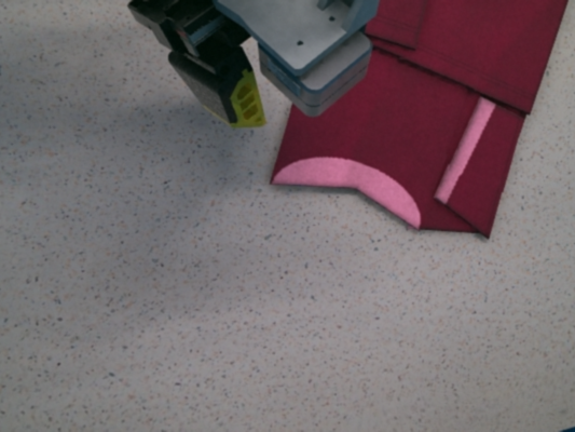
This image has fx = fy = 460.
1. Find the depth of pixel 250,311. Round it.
The depth is 44 cm.
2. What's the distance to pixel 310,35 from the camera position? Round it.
That's 21 cm.
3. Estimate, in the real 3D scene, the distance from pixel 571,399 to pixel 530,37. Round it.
It comes to 41 cm.
